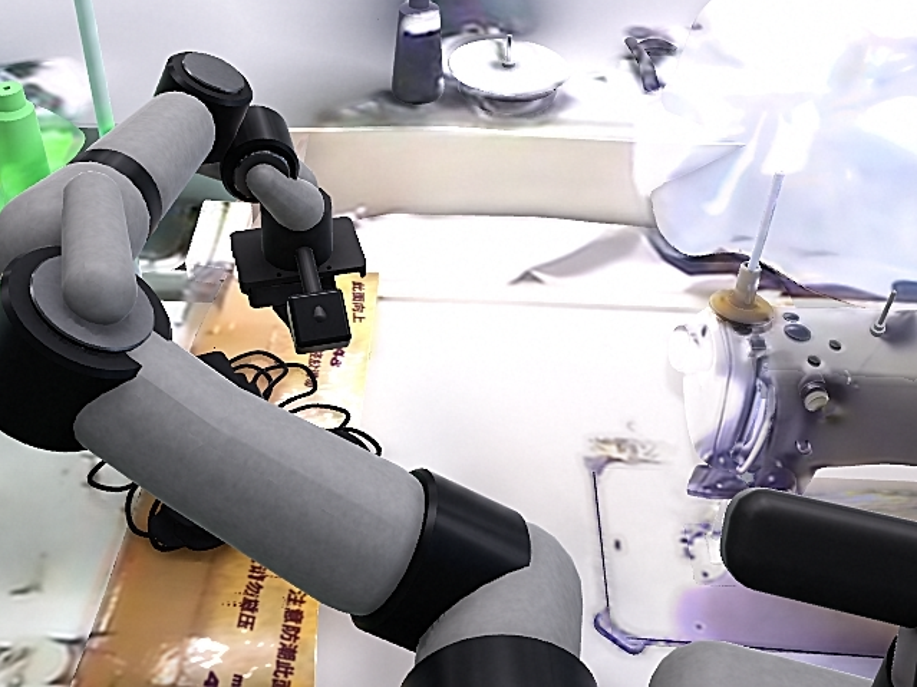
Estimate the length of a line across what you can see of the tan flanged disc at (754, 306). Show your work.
Physical size ≈ 3.5 cm
Opposite edges: (734, 287), (770, 321)
Size in pixels = sqrt((770 - 734)^2 + (321 - 287)^2) = 50 px
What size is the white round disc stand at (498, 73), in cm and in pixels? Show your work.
Physical size ≈ 16.3 cm
Opposite edges: (449, 56), (556, 93)
Size in pixels = sqrt((556 - 449)^2 + (93 - 56)^2) = 113 px
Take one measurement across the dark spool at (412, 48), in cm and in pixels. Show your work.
Physical size ≈ 6.5 cm
Opposite edges: (394, 48), (441, 48)
Size in pixels = 441 - 394 = 47 px
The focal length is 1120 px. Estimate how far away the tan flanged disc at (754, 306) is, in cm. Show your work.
Distance from the camera = focal length * physical size / size in pixels = 1120 * 3.5 / 50 = 78.4 cm
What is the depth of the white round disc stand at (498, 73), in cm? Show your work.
Distance from the camera = focal length * physical size / size in pixels = 1120 * 16.3 / 113 = 161.6 cm
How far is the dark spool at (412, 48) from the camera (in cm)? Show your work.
Distance from the camera = focal length * physical size / size in pixels = 1120 * 6.5 / 47 = 154.9 cm
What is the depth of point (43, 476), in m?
1.04
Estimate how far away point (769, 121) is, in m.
1.48
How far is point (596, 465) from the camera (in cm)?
103.6
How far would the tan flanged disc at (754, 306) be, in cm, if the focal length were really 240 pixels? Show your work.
Distance from the camera = focal length * physical size / size in pixels = 240 * 3.5 / 50 = 16.8 cm
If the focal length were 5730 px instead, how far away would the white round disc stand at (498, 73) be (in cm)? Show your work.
Distance from the camera = focal length * physical size / size in pixels = 5730 * 16.3 / 113 = 826.5 cm
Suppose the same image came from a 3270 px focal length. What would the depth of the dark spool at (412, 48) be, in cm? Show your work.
Distance from the camera = focal length * physical size / size in pixels = 3270 * 6.5 / 47 = 452.2 cm
